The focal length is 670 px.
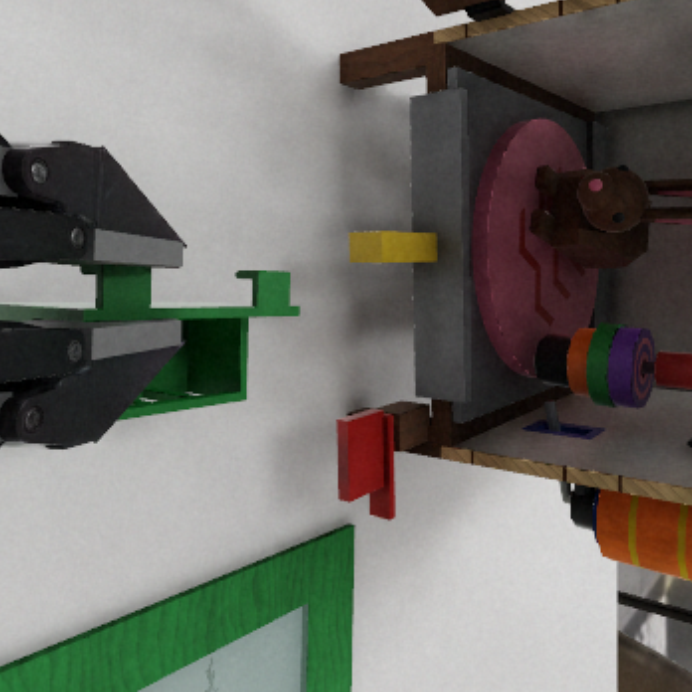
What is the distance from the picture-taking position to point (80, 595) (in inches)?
9.49

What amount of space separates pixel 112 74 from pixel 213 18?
5.1 centimetres

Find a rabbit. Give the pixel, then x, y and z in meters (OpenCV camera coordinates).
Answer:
(585,225), at (0.113, -0.057, 0.292)

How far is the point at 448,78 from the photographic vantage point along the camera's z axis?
266mm

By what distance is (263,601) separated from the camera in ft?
0.96

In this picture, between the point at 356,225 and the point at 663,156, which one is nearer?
the point at 356,225

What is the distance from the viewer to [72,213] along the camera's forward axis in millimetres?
129

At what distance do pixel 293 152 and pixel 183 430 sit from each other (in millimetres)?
124

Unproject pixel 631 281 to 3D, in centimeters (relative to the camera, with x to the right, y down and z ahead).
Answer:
(17.8, -4.2, 38.6)

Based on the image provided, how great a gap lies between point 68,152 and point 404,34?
0.865 ft

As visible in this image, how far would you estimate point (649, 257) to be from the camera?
37.6 cm

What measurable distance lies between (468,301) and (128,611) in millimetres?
166

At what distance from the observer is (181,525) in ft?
0.88

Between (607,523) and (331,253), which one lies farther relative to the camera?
(331,253)

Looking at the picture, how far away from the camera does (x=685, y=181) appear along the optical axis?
26.4cm

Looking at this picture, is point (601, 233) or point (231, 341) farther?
point (601, 233)

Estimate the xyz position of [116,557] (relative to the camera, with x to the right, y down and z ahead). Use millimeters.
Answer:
(-74, 69, 249)

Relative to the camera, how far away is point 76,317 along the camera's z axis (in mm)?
159
